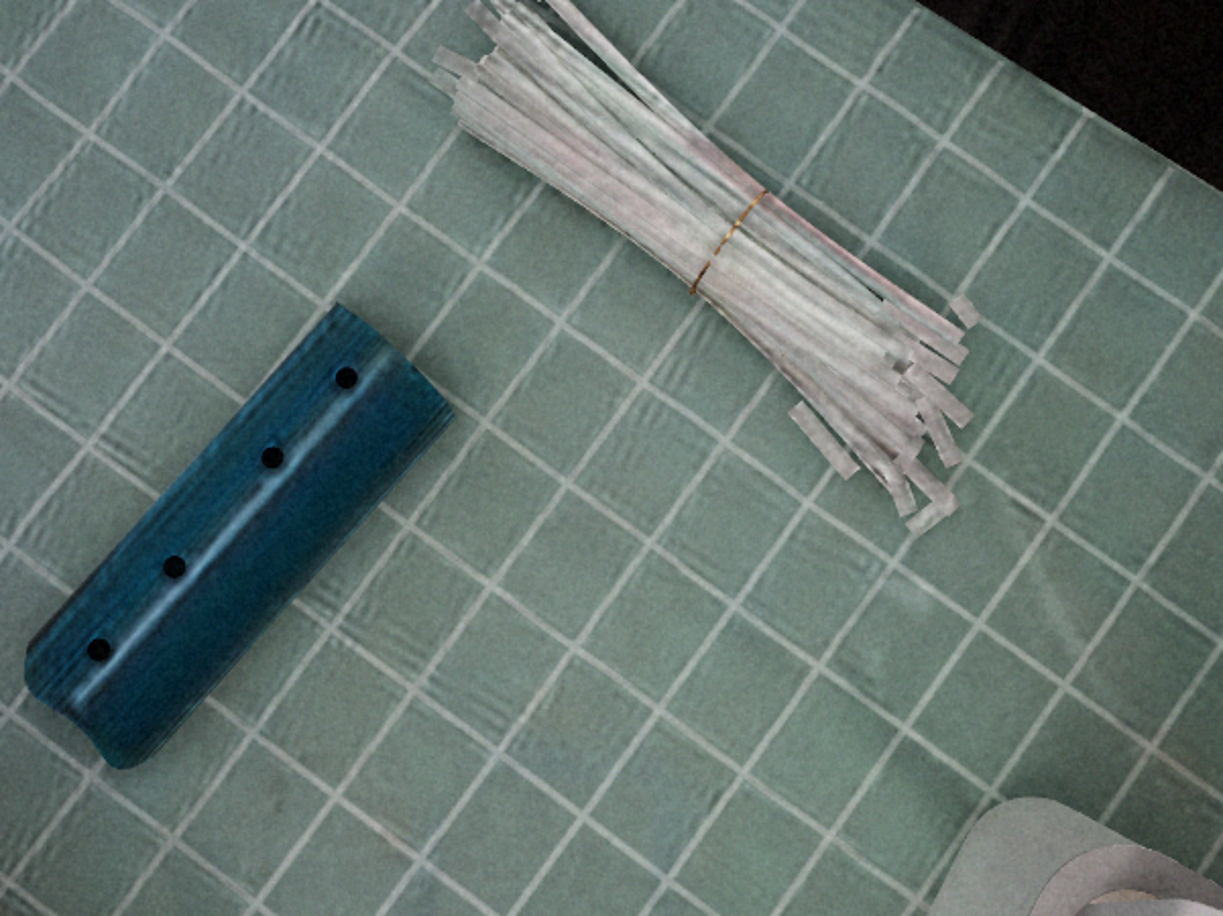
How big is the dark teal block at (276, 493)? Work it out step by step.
True size ≈ 17.3 cm
Edges: (71, 720), (402, 355)
Apparent size = √((402 − 71)² + (720 − 355)²) = 493 px
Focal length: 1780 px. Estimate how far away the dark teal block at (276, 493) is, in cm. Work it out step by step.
Depth = focal length × true size / apparent size = 1780 × 17.3 / 493 = 62.5 cm
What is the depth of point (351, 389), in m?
0.642
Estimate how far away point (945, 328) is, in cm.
66.1
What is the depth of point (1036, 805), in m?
0.616
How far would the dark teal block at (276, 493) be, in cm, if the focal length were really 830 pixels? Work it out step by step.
Depth = focal length × true size / apparent size = 830 × 17.3 / 493 = 29.1 cm
